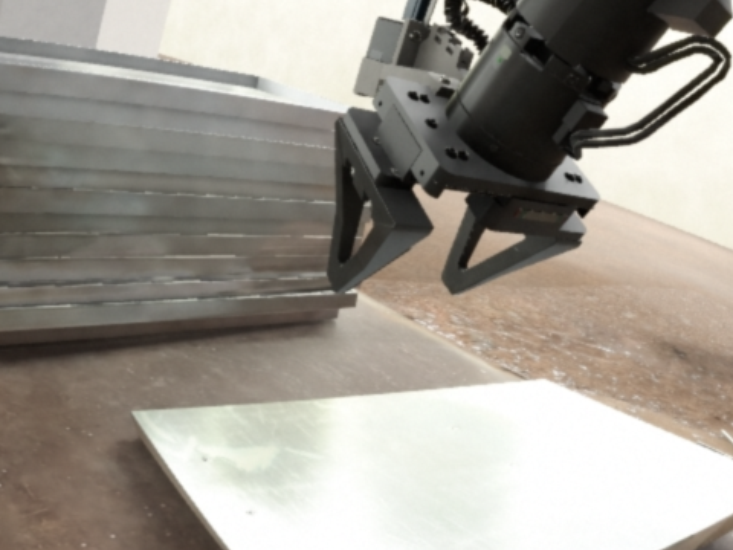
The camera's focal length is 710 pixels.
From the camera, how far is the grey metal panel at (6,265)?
About 775 mm from the camera.

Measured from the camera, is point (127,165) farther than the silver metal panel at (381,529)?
Yes

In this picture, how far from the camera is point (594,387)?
Looks like 1169 mm.

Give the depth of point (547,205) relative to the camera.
It's roughly 301 mm from the lens.

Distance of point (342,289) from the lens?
That's 337 mm.

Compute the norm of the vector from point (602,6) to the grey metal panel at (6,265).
approx 751 mm

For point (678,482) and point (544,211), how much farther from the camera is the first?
By about 395 mm.

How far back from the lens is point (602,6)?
Its depth is about 238 mm.

